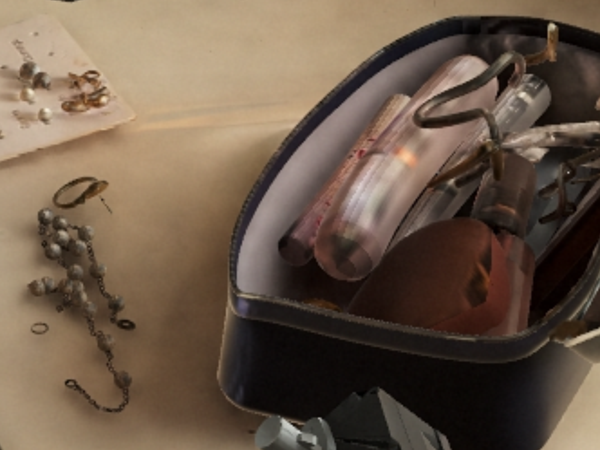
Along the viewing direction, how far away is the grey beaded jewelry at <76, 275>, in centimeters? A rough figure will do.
~112 cm

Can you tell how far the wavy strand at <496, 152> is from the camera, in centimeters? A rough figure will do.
~109 cm

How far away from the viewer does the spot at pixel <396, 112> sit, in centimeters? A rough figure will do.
~115 cm

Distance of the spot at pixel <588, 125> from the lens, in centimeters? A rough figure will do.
~115 cm

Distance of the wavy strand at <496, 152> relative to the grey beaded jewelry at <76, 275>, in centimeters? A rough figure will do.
~15 cm

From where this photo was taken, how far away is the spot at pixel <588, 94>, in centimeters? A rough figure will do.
~117 cm

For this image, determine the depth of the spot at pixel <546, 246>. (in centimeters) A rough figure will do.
~111 cm

